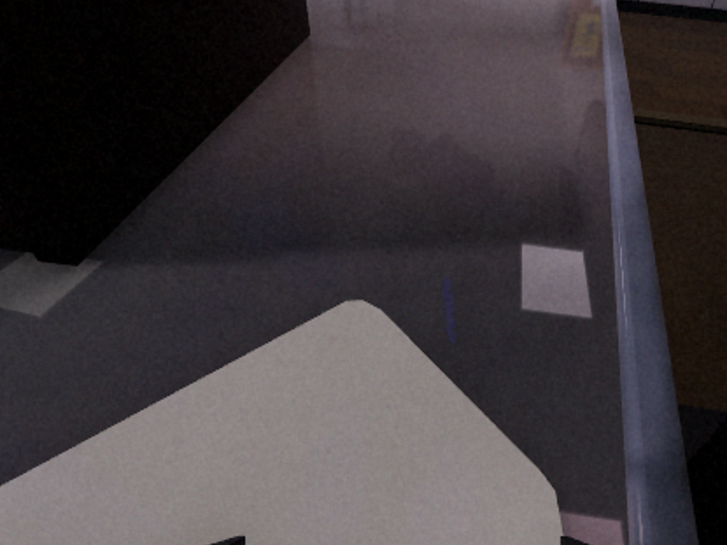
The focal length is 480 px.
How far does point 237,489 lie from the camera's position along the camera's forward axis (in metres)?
0.107

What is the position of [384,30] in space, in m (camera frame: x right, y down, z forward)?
(0.020, -0.177, 0.365)

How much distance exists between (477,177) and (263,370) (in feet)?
0.418

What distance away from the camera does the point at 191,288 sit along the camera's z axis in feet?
0.529

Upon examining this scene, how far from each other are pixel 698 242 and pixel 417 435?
1.576 meters

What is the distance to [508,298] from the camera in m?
0.150

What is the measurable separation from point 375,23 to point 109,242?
0.927 ft

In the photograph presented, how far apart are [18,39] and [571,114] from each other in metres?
0.234

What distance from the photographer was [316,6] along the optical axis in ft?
1.347

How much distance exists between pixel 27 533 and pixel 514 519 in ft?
0.326

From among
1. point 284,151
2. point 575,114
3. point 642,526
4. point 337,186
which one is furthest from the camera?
point 575,114

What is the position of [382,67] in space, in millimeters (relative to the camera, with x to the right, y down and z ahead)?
(15, -127, 308)

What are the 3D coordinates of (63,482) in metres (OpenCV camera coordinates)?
(-0.063, 0.046, 0.112)

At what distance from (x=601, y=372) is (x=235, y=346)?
0.105m

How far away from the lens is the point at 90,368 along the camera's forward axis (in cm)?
13.9

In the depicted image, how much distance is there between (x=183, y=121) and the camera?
0.218m

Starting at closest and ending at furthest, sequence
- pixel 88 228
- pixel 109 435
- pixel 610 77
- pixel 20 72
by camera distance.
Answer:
1. pixel 109 435
2. pixel 20 72
3. pixel 88 228
4. pixel 610 77

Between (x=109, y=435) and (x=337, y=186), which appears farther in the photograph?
(x=337, y=186)

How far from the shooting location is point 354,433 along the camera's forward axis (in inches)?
4.54

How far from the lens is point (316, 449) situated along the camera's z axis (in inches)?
4.45

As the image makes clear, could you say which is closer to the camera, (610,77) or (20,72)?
(20,72)

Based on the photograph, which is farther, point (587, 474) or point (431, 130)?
point (431, 130)

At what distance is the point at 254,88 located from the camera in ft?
0.914
